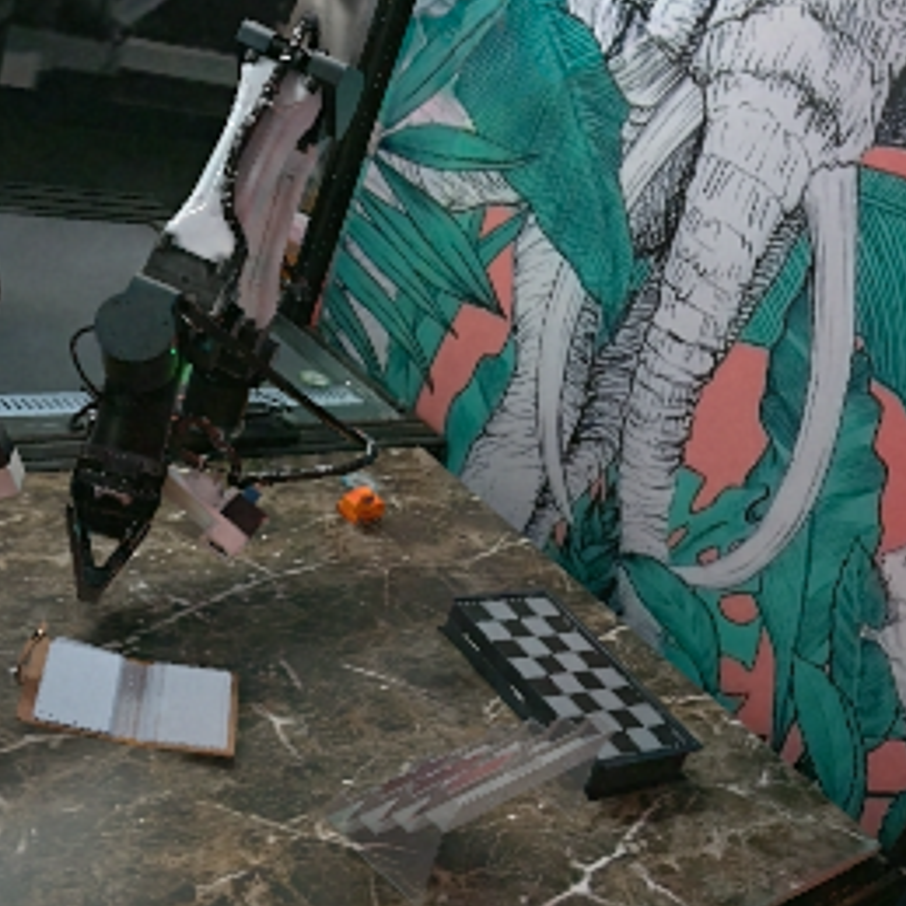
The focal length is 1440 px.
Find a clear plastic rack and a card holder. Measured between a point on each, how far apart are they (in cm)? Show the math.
Clear plastic rack: at (393, 827), depth ≈ 103.2 cm
Card holder: at (54, 680), depth ≈ 106.6 cm
Gap in the image plane ≈ 27.6 cm
Depth gap = 106.6 − 103.2 = 3.4 cm
Total distance = √(gap in the image plane² + depth gap²) = √(27.6² + 3.4²) = 27.8 cm
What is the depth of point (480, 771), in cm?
105.3
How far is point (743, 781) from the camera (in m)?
1.35
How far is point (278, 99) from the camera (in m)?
1.19
